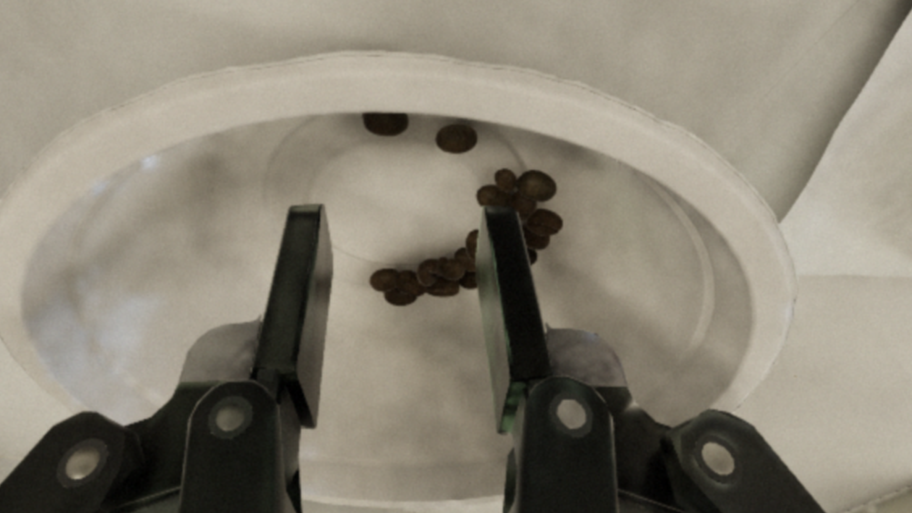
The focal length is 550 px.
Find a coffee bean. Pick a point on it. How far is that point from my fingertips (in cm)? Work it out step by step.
Where the fingertips would meet: pixel (403, 229), depth ≈ 11.7 cm
Coffee bean: pixel (458, 133), depth ≈ 13.1 cm
Ahead = object depth - fingertip depth = 13.1 - 11.7 = 1.4 cm
Right of the fingertips ≈ 1.3 cm
Down from the fingertips ≈ -2.2 cm
Straight-line distance = √(ahead² + right² + down²) = √(1.4² + 1.3² + (-2.2)²) = 2.9 cm
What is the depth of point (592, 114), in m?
0.067
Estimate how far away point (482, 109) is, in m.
0.067
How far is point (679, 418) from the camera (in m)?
0.128
